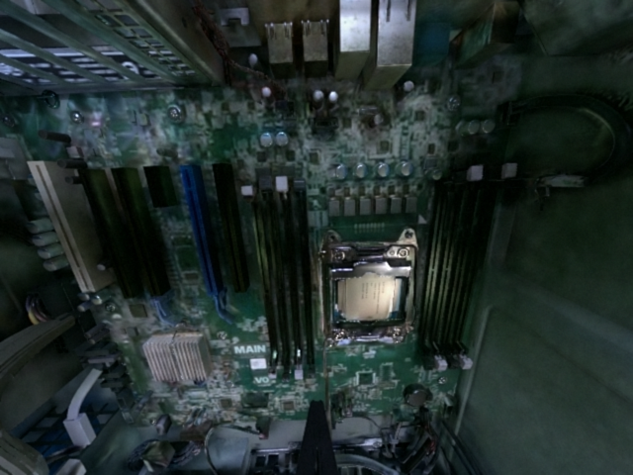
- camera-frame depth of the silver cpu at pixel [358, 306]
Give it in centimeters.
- 15.8 centimeters.
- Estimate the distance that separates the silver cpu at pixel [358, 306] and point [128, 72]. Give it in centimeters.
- 19.7 centimeters.
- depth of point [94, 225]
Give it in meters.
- 0.143 meters.
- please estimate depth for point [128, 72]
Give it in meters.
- 0.105 meters.
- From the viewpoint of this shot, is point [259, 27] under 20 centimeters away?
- Yes.
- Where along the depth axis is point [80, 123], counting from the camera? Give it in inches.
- 4.9 inches.
